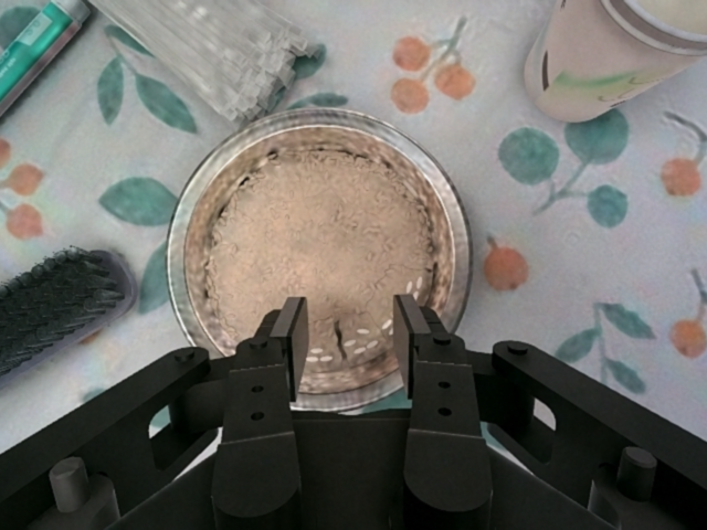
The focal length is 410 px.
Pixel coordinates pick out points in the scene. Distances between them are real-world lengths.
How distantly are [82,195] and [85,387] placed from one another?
0.330 ft

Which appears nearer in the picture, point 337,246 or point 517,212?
point 337,246

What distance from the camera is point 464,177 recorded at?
0.729ft

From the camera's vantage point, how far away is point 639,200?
0.222m

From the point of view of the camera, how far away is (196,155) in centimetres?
22.2

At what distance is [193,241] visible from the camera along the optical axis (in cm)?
18.5

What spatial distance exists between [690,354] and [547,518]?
8.42 inches

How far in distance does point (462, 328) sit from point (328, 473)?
159mm

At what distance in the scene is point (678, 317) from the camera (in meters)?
0.218

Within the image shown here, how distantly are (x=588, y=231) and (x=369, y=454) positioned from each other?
0.197 meters

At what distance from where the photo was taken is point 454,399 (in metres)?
0.079

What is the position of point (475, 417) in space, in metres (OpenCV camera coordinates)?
(0.022, 0.027, 0.074)

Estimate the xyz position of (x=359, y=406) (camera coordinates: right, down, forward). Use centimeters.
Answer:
(0.2, 6.0, 17.6)

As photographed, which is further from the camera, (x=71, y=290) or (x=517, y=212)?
(x=517, y=212)

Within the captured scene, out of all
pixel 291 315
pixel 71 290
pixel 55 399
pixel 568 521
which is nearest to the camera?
pixel 568 521

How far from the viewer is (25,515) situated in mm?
67

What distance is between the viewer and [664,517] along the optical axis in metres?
0.068
